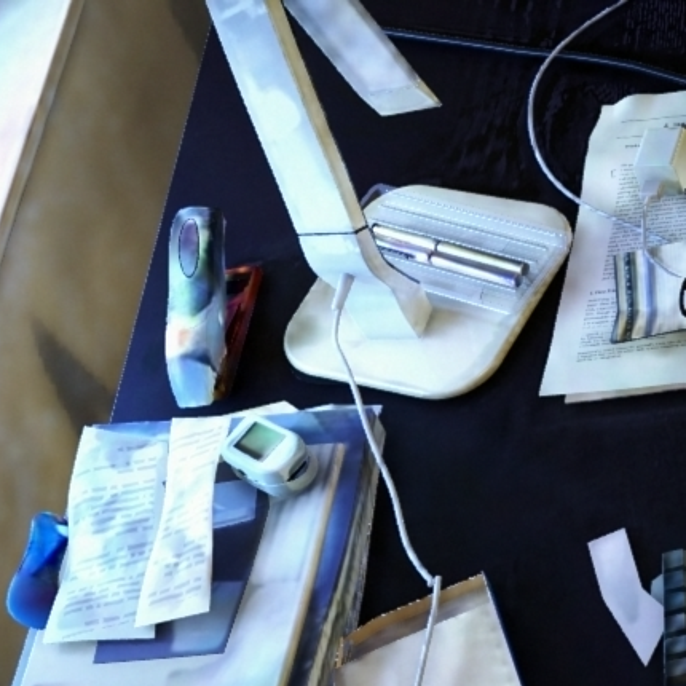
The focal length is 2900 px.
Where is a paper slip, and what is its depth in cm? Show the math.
Location: (637, 611)
Edge pixels: (609, 607), (644, 590)
Apparent size = √((644 - 609)² + (607 - 590)²) = 39 px
Actual size ≈ 2.4 cm
Depth = focal length × actual size / apparent size = 2900 × 2.4 / 39 = 178.5 cm
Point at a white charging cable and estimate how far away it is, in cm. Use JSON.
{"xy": [654, 190], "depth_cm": 196.9}
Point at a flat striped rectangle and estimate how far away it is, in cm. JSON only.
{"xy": [650, 297], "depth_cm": 192.1}
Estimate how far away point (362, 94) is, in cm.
200.5
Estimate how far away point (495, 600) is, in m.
1.813
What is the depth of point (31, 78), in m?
2.279
